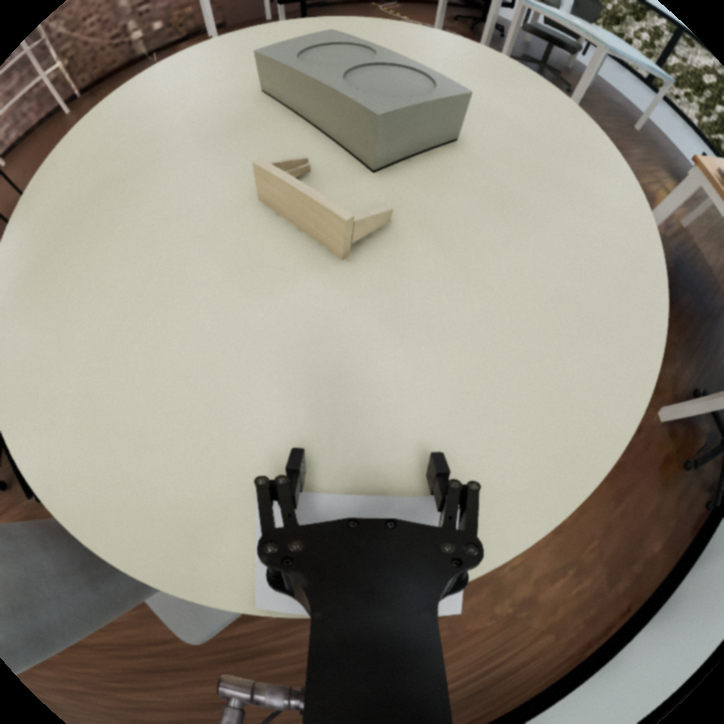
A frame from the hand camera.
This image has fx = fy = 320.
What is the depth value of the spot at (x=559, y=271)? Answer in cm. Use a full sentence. From the lens, the spot at (x=559, y=271) is about 24.3 cm away.
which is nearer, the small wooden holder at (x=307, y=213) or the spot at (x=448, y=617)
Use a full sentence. Comparing the small wooden holder at (x=307, y=213) with the spot at (x=448, y=617), the nearer to the camera is the small wooden holder at (x=307, y=213).
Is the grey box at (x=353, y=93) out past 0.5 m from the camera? no
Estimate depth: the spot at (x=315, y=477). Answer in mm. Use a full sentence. Measured from the camera, the spot at (x=315, y=477) is 194 mm away.
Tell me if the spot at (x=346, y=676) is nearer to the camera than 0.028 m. no
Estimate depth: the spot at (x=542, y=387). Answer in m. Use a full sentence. The z-distance from the camera to the spot at (x=542, y=387) is 0.214 m.
